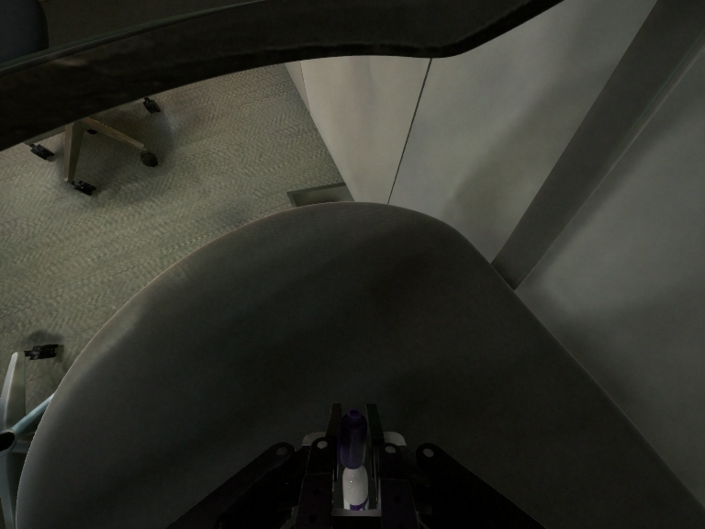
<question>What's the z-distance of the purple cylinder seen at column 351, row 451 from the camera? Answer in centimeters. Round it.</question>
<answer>13 cm from the camera.</answer>
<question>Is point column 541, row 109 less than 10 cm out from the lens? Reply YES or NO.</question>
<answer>NO</answer>
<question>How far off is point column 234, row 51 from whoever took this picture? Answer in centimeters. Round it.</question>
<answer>Looks like 12 cm.</answer>
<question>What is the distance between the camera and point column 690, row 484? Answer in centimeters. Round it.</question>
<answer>I'd estimate 23 cm.</answer>
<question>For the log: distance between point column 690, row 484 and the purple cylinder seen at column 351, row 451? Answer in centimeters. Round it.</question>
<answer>I'd say 40 cm.</answer>
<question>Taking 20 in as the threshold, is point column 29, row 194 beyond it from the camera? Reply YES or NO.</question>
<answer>YES</answer>
